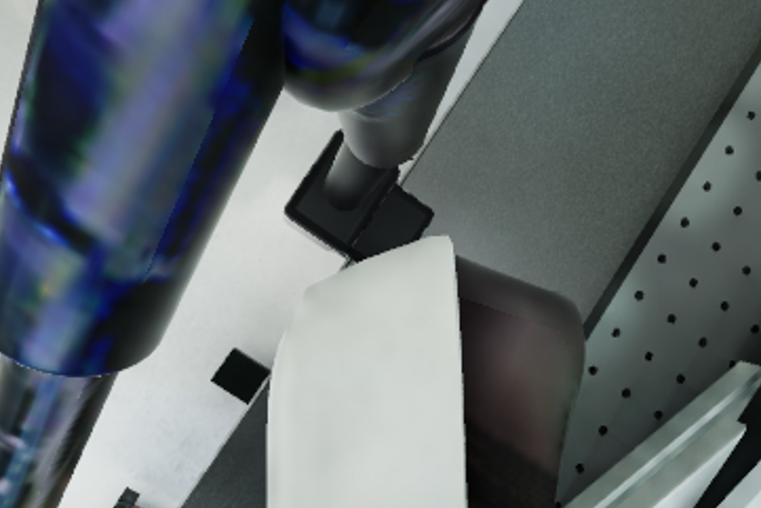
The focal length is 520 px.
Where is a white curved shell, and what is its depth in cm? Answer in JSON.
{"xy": [367, 365], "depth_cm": 14.2}
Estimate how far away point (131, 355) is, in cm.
7.0
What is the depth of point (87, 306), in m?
0.06
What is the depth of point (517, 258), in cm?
29.7
